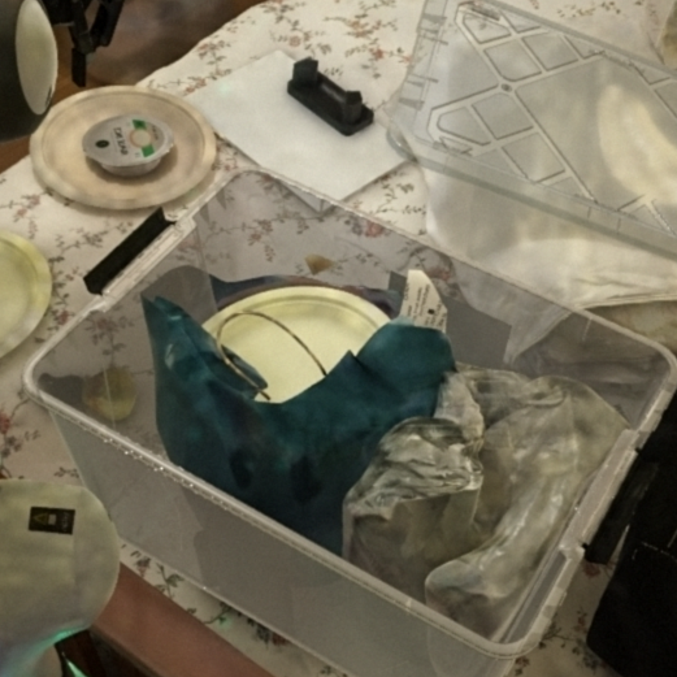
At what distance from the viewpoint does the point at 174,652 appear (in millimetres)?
1071

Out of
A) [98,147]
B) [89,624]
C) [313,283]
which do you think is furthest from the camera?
[98,147]

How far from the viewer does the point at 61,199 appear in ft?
5.269

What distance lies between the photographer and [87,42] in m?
1.220

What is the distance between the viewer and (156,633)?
42.65 inches

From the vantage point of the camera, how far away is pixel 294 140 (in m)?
1.713

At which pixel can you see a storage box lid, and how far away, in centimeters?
[484,121], 140.7 centimeters

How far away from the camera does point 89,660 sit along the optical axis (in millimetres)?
1299

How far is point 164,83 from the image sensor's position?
1785 mm

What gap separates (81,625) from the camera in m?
0.763

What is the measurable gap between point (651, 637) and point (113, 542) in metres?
0.559

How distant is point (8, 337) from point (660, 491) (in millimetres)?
784

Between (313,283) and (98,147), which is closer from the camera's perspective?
(313,283)

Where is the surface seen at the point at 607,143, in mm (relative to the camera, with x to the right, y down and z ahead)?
(333, -241, 1444)

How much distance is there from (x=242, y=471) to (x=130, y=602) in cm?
16.4

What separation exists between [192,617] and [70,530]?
374mm

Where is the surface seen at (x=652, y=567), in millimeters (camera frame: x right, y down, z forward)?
(291, 212, 1070)

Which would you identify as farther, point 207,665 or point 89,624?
point 207,665
